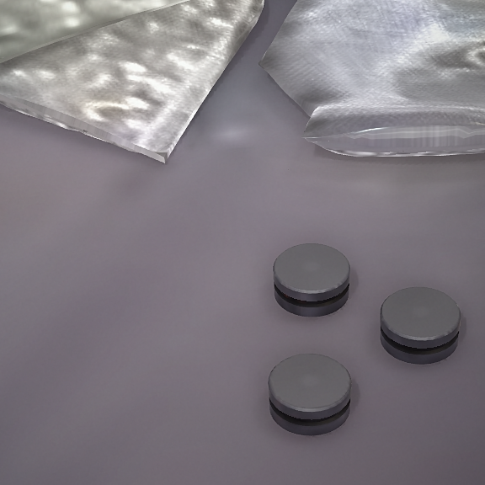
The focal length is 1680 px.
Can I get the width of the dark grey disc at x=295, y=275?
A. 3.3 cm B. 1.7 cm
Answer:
A.
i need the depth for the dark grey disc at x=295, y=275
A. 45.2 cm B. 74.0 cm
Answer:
B.
